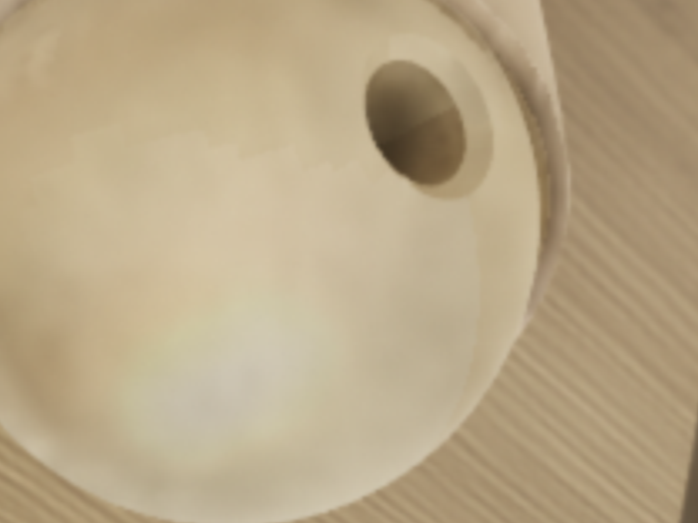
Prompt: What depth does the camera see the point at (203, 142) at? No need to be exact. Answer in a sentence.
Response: The distance from the camera to the point at (203, 142) comes out to 11cm.

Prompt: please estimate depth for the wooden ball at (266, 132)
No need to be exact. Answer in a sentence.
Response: The range from the camera to the wooden ball at (266, 132) is 12cm.

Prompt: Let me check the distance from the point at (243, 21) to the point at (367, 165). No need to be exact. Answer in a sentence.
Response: The direct distance between the point at (243, 21) and the point at (367, 165) works out to 1cm.

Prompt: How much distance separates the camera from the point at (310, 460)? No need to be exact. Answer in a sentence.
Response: From the lens, the point at (310, 460) is about 12cm away.

